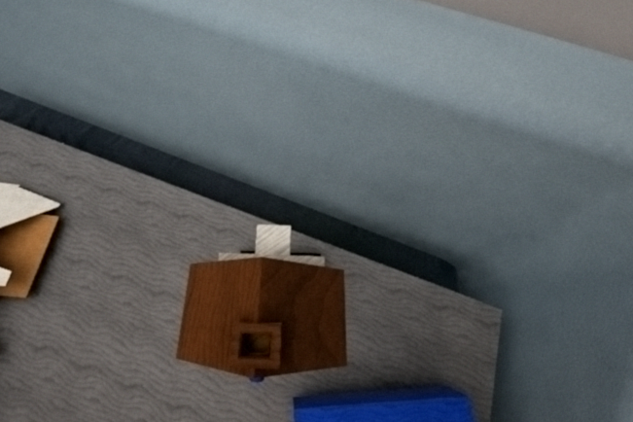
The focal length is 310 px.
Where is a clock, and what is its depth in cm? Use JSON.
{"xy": [247, 313], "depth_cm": 14.8}
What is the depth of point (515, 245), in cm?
44.8
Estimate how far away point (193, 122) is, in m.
0.512
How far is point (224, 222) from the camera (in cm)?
45.3
